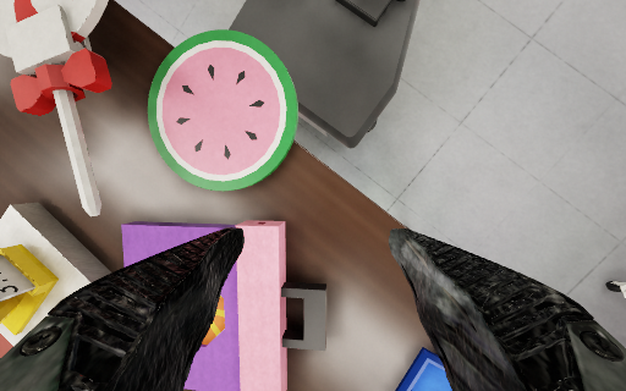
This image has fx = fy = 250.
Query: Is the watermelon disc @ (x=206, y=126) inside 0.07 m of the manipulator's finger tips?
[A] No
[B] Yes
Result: [A] No
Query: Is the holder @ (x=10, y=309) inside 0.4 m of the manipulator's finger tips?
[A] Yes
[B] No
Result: [A] Yes
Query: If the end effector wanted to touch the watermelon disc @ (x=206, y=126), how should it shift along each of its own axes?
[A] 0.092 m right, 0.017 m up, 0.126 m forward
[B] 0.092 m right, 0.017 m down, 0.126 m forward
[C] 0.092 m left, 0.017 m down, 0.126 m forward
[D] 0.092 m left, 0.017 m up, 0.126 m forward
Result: [D] 0.092 m left, 0.017 m up, 0.126 m forward
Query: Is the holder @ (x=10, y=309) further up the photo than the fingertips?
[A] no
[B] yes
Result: [A] no
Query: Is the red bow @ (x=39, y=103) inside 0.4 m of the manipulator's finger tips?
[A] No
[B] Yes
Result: [B] Yes
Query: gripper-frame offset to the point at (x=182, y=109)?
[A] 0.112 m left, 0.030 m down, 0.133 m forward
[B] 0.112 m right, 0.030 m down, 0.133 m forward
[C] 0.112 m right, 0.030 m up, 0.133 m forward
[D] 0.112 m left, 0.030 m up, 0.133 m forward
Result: [D] 0.112 m left, 0.030 m up, 0.133 m forward
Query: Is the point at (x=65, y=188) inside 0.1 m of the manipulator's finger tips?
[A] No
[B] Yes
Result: [A] No
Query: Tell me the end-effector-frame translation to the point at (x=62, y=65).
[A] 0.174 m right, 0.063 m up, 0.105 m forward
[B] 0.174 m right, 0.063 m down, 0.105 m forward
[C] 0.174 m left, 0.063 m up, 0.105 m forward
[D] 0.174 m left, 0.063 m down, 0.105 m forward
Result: [C] 0.174 m left, 0.063 m up, 0.105 m forward
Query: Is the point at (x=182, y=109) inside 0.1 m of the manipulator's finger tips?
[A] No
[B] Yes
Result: [A] No
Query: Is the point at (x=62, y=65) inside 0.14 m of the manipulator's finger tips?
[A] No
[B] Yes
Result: [A] No
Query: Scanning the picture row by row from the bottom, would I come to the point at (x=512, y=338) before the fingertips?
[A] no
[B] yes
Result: [B] yes
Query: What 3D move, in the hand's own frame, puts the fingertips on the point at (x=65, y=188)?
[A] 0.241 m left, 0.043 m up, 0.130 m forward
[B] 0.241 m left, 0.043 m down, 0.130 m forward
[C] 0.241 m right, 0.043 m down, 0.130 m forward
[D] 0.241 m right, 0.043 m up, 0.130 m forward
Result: [B] 0.241 m left, 0.043 m down, 0.130 m forward
